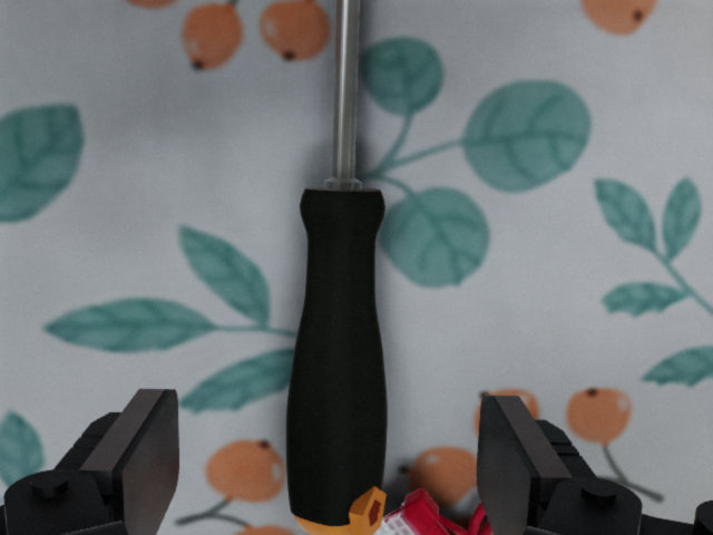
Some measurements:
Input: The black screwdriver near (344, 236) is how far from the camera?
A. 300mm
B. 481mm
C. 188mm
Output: C
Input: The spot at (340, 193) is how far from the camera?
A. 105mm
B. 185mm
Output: B
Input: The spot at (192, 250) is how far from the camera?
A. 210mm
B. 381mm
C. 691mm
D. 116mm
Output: A
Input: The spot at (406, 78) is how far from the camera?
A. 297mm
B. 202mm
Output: B
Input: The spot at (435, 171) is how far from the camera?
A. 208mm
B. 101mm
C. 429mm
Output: A
